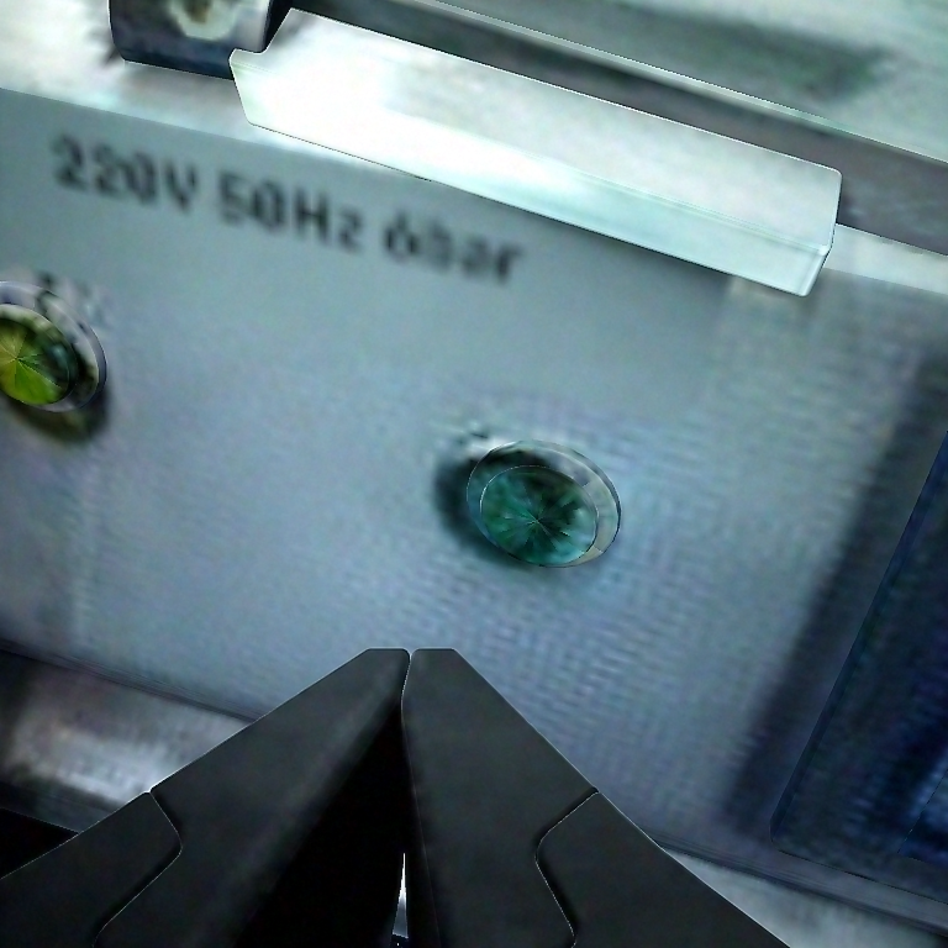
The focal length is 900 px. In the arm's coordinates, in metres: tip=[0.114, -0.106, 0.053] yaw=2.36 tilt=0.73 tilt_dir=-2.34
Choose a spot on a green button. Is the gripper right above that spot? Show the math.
Green button: pixel (522, 501)
Spot straight below the gripper: (453, 838)
Offset right in the image: about 0.014 m
Offset up in the image: about 0.040 m
Image right, in the arm's axes = (cos(yaw), sin(yaw)) = (cos(2.36), sin(2.36)) = (-0.710, 0.704)
Image up, in the arm's axes = (-sin(yaw), cos(yaw)) = (-0.704, -0.710)
Move = offset right * image right + offset up * image up = 0.014 * (-0.710, 0.704) + 0.040 * (-0.704, -0.710) = (-0.038, -0.019) m
Goal = tip + move = (0.114, -0.106) + (-0.038, -0.019) = (0.076, -0.125) m
Length of the move = sqrt((-0.038)^2 + (-0.019)^2) = 0.042 m
Lined up (within 0.02 m)? 0.042 >= 0.02, so no
